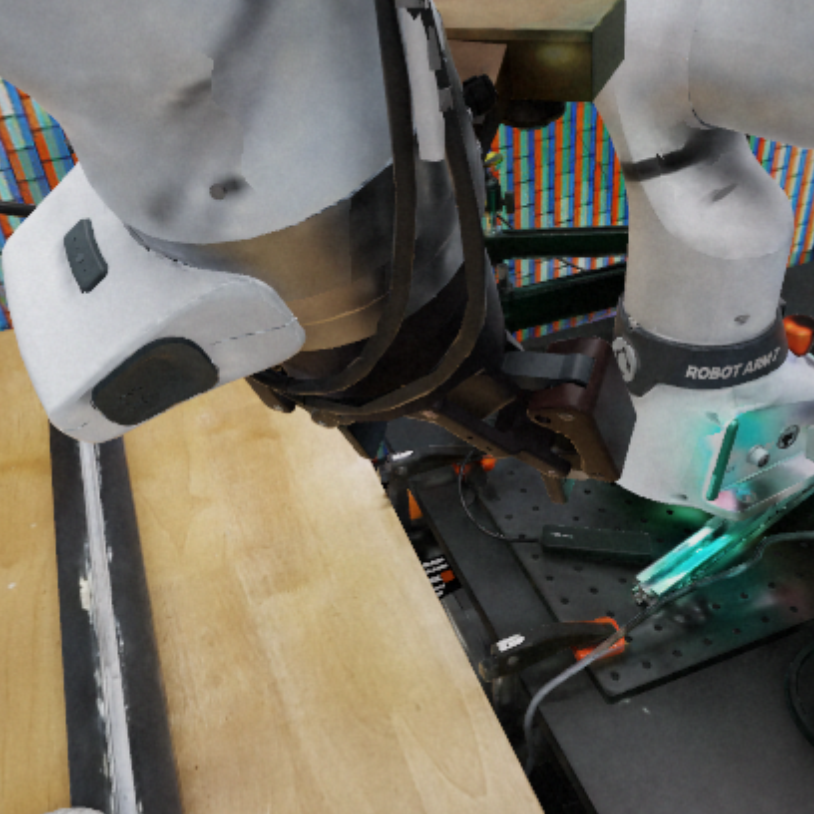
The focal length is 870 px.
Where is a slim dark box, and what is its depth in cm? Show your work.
Position in the image: (557, 535)
Opposite edges: (541, 538), (650, 548)
Size in the image = sqrt((650 - 541)^2 + (548 - 538)^2) = 109 px
Real size: about 8.7 cm
Depth = focal length * real size / size in the image = 870 * 8.7 / 109 = 69.4 cm
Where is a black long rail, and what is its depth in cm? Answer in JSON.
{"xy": [104, 741], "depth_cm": 60.6}
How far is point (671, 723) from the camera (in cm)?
60.1
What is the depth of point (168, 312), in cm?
19.7
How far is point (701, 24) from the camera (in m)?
0.498
